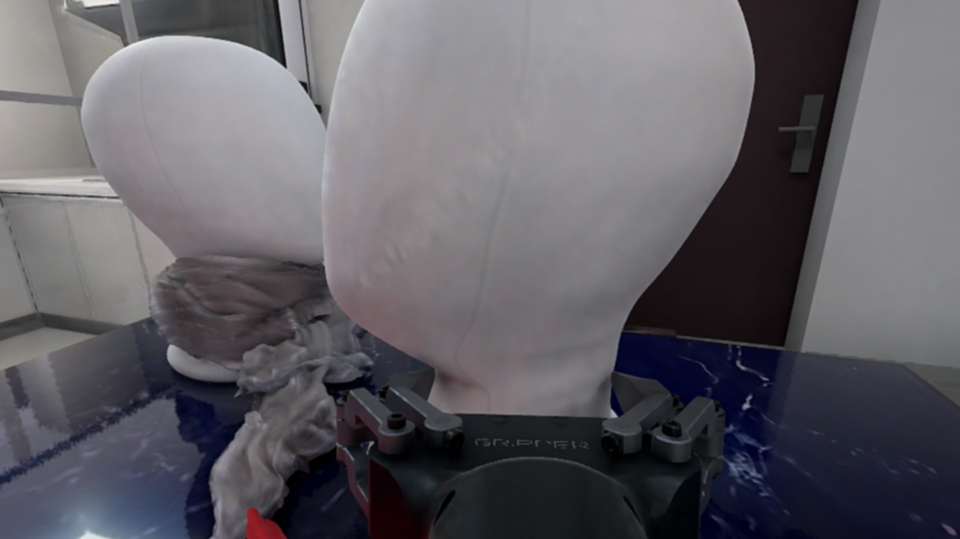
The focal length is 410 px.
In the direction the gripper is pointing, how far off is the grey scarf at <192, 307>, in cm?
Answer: About 9.3 cm
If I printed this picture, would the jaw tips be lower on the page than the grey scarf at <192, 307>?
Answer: Yes
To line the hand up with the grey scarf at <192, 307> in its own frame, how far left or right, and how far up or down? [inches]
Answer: Left by 10.4 in, up by 0.7 in
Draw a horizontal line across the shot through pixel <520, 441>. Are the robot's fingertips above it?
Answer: Yes
